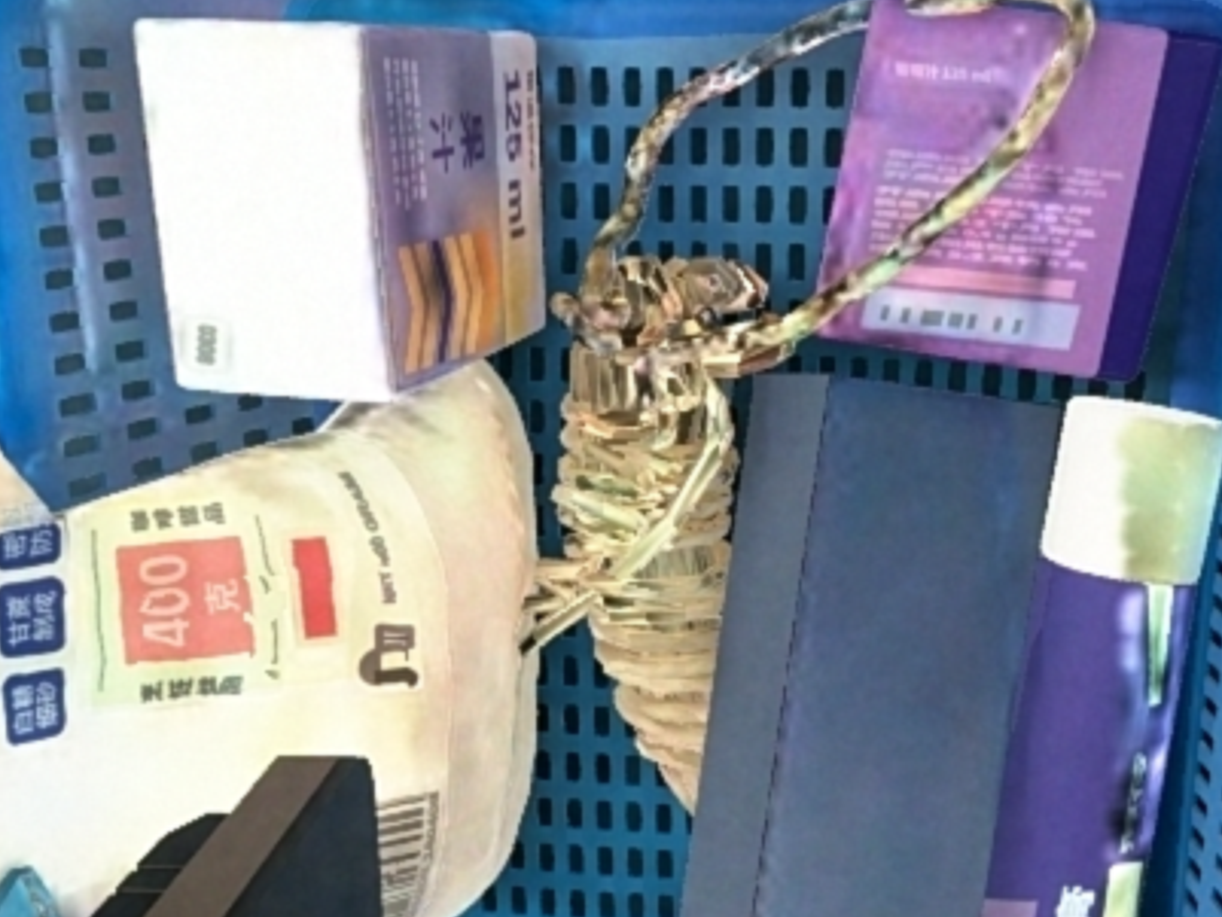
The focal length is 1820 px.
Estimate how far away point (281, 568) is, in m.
0.332
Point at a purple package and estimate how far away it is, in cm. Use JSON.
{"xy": [1074, 236], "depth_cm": 33.8}
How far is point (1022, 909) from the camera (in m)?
0.385
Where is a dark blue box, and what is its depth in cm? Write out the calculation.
Pixel: (866, 717)
Endpoints: (704, 754), (999, 796)
Size in pixels = √((999 - 704)² + (796 - 754)²) = 298 px
Physical size ≈ 6.2 cm
Distance = focal length × physical size / size in pixels = 1820 × 6.2 / 298 = 37.9 cm
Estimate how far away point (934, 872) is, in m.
0.366
